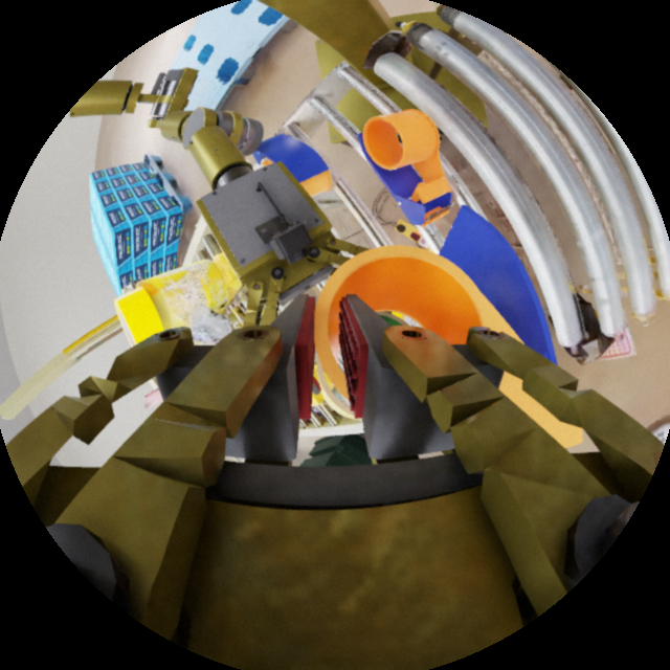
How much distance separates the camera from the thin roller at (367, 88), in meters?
0.209
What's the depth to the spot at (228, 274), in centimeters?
44.5
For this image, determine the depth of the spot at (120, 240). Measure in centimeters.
105.4
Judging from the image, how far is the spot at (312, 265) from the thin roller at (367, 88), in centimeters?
30.0
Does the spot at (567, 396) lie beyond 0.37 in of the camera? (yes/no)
Yes.
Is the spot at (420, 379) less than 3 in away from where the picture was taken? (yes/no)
Yes.
